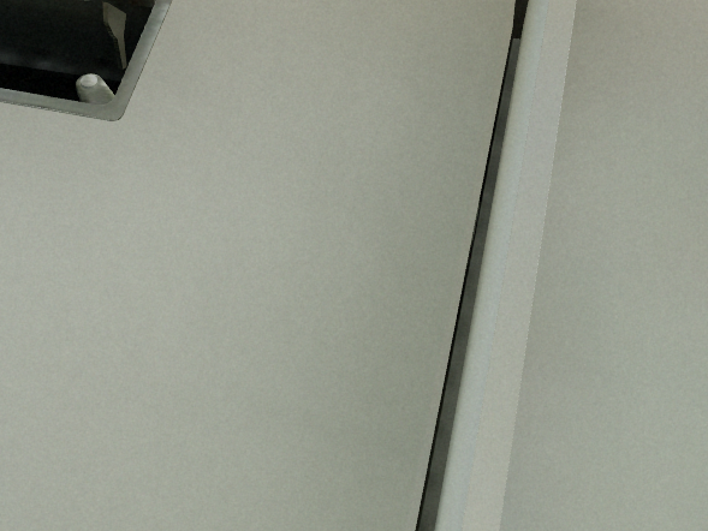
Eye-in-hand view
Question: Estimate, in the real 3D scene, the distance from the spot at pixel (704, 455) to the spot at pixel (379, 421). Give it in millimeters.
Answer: 149

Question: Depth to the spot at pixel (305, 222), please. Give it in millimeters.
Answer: 600

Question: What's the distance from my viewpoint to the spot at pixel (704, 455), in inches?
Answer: 20.7

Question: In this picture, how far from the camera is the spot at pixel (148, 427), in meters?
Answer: 0.522

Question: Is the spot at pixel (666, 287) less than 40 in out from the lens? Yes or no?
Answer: Yes

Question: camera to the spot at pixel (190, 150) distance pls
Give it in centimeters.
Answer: 62.8

